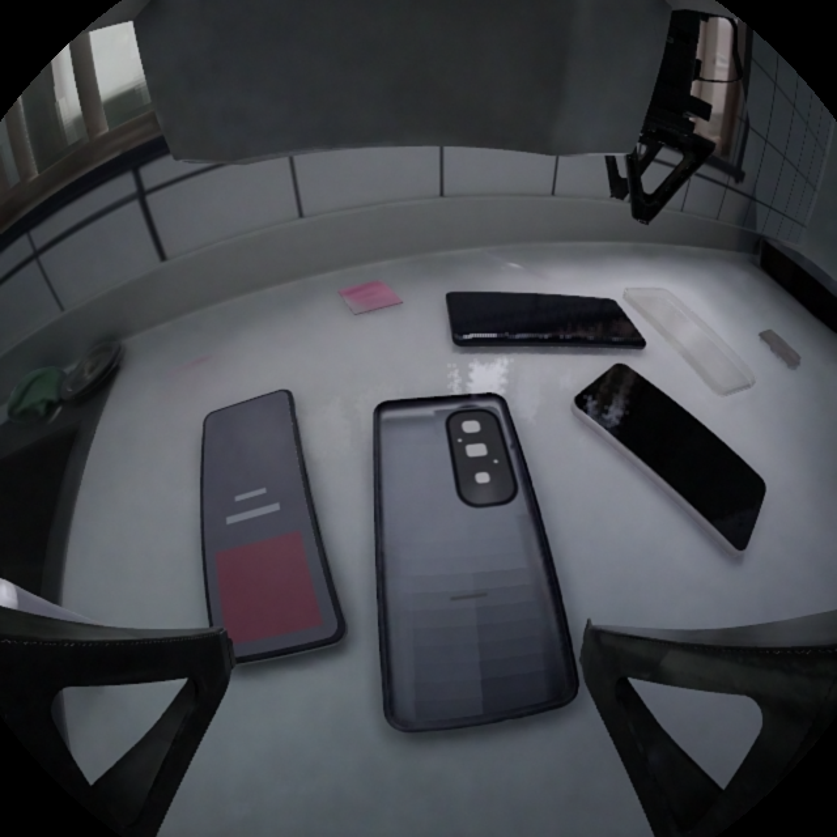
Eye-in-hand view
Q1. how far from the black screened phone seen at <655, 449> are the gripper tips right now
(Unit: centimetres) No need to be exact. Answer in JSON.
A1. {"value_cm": 18}

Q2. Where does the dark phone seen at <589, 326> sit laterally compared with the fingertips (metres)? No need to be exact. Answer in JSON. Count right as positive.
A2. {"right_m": 0.14}

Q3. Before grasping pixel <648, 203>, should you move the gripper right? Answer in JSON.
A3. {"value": true}

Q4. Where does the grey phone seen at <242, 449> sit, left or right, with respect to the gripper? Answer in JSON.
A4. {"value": "left"}

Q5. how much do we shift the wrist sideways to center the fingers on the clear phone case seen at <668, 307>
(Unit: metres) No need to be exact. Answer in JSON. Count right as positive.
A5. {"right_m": 0.27}

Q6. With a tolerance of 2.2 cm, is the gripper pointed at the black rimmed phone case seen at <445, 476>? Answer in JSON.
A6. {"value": false}

